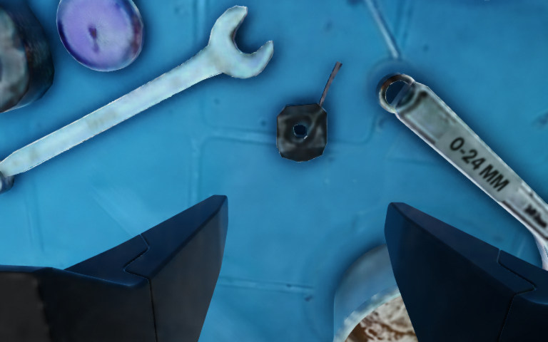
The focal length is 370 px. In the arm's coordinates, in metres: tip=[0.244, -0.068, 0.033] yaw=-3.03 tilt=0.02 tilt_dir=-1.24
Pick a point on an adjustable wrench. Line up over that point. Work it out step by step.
Adjustable wrench: pixel (500, 179)
Where the gripper would land: (297, 133)
Offset right in the picture ≈ 0.103 m
Offset up in the picture ≈ -0.016 m
Picture right, in the arm's axes = (cos(yaw), sin(yaw)) = (cos(-3.03), sin(-3.03)) = (-0.994, -0.111)
Picture up, in the arm's axes = (-sin(yaw), cos(yaw)) = (0.111, -0.994)
Move = offset right * picture right + offset up * picture up = 0.103 * (-0.994, -0.111) + (-0.016) * (0.111, -0.994) = (-0.104, 0.004) m
New position = tip + move = (0.244, -0.068) + (-0.104, 0.004) = (0.140, -0.064) m
Distance to move = sqrt((-0.104)^2 + 0.004^2) = 0.104 m
Lined up to begin with (within 0.02 m)? 0.104 >= 0.02, so no
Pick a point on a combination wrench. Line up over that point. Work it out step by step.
Combination wrench: pixel (62, 140)
Where the gripper would land: (297, 133)
Offset right in the picture ≈ -0.121 m
Offset up in the picture ≈ -0.007 m
Picture right, in the arm's axes = (cos(yaw), sin(yaw)) = (cos(-3.03), sin(-3.03)) = (-0.994, -0.111)
Picture up, in the arm's axes = (-sin(yaw), cos(yaw)) = (0.111, -0.994)
Move = offset right * picture right + offset up * picture up = -0.121 * (-0.994, -0.111) + (-0.007) * (0.111, -0.994) = (0.119, 0.020) m
New position = tip + move = (0.244, -0.068) + (0.119, 0.020) = (0.363, -0.048) m
Distance to move = sqrt(0.119^2 + 0.020^2) = 0.121 m
Lined up to begin with (within 0.02 m)? 0.121 >= 0.02, so no
